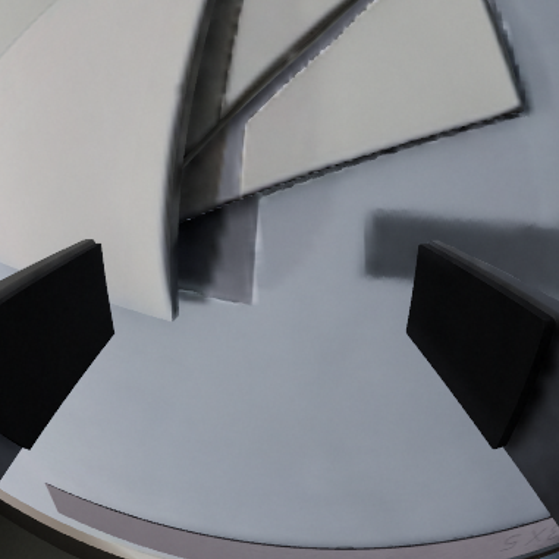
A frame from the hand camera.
Which one is more distant from the lens: point (457,525) or point (46,371)? -> Point (457,525).
Depth to point (25,486), please. -> 30.9cm.
Any idea how far point (257,523) is from point (46,371)? -> 25.2cm.
Could you tell me how far apart point (173,435) and point (25,486) really are? -> 32.8cm.
What's the range from the camera to point (484,191)? -> 14.0cm.
